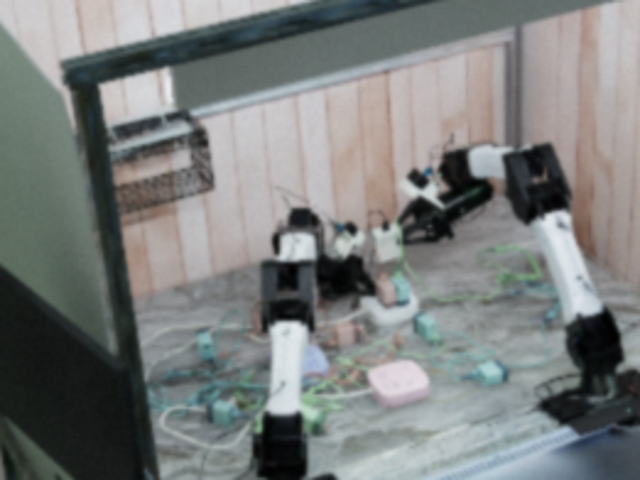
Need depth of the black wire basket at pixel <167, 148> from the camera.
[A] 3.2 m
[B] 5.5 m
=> A
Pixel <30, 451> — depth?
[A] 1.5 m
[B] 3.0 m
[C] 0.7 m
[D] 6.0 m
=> B
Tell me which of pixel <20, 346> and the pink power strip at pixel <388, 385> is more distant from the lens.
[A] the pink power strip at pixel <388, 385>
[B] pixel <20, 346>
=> A
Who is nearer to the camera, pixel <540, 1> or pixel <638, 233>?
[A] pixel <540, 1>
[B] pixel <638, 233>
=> A
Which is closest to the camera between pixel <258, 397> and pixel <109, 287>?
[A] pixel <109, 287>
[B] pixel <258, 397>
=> A
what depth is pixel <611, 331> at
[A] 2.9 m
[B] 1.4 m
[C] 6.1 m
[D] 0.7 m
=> A
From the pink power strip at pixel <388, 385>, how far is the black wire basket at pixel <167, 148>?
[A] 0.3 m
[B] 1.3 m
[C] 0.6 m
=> C
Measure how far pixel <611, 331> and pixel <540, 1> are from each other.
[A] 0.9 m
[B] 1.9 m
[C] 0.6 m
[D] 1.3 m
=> A
